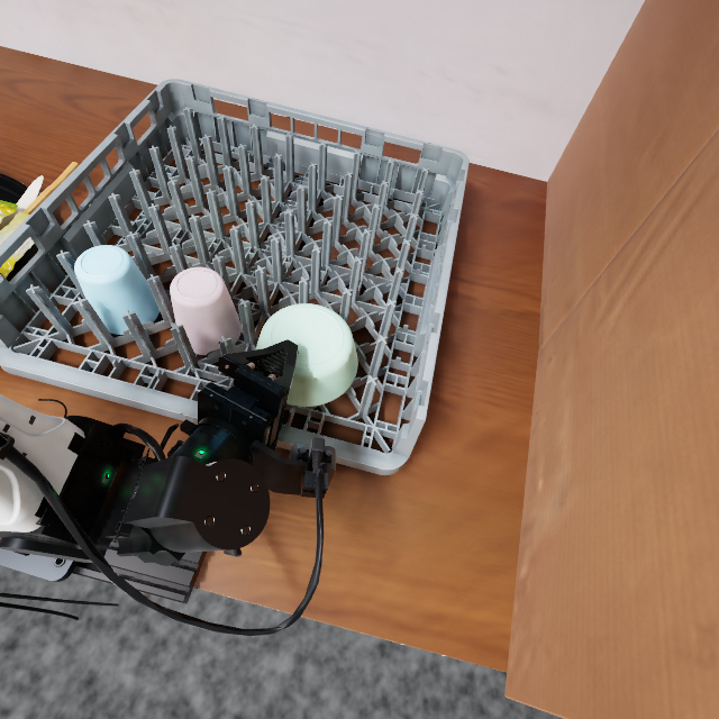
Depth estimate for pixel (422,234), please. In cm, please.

~68.6 centimetres

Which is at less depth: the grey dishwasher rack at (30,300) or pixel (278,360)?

pixel (278,360)

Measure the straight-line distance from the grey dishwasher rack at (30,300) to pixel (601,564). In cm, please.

~65.7 centimetres

